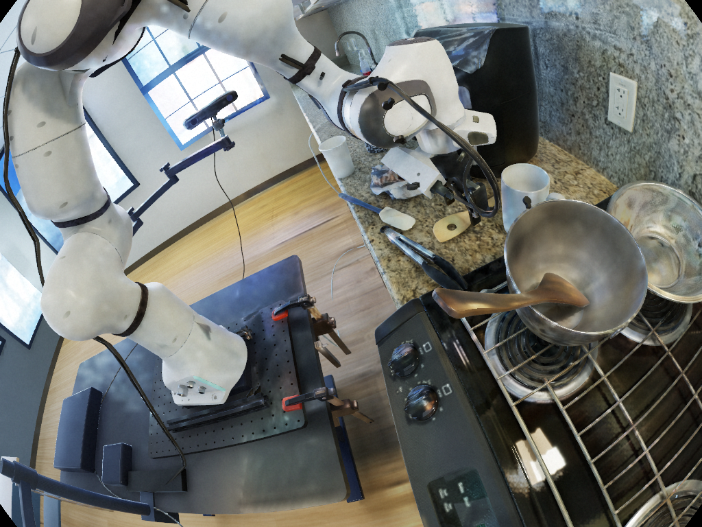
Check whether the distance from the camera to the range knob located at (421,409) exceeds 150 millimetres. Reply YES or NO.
YES

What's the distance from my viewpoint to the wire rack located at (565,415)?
268 millimetres

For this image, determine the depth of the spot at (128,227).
377 millimetres

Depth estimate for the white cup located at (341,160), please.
819 millimetres

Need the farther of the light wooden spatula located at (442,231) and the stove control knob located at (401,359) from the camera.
the light wooden spatula

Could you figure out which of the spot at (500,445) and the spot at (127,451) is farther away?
the spot at (127,451)

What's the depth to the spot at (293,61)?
327 millimetres

